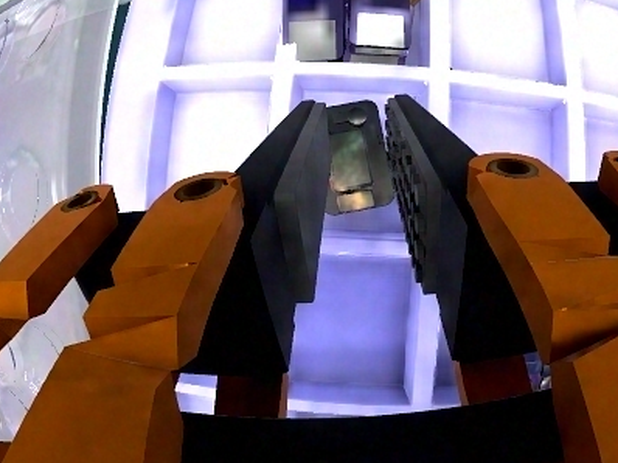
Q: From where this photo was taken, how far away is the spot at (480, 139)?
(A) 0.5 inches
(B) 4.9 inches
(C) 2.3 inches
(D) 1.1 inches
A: (B) 4.9 inches
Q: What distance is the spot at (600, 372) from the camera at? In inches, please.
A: 0.5 inches
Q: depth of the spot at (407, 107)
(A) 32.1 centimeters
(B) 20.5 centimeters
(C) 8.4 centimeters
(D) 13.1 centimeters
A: (C) 8.4 centimeters
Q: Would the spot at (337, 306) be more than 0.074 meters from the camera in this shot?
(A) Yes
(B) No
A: (A) Yes
